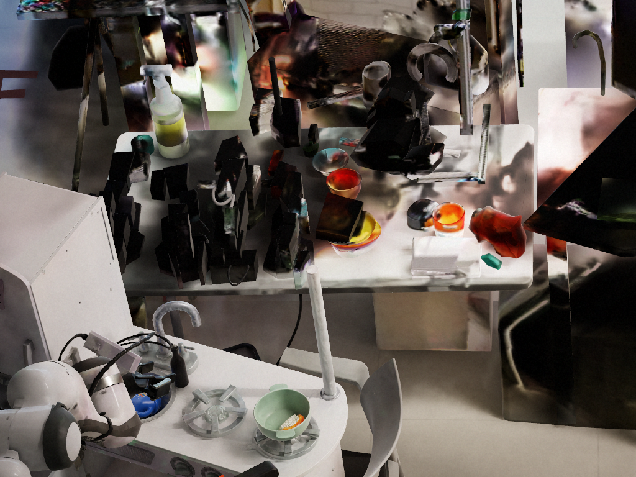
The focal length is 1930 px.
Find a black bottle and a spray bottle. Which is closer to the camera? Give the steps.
Black bottle: at (178, 368), depth ~ 411.7 cm
Spray bottle: at (166, 128), depth ~ 509.3 cm
Depths: 411.7 < 509.3
Closer to the camera: black bottle
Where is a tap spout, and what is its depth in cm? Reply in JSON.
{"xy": [173, 304], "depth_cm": 411.9}
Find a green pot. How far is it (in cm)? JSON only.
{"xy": [276, 410], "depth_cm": 402.8}
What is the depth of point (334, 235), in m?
4.757
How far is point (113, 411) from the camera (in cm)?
376.3
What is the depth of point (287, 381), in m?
4.139
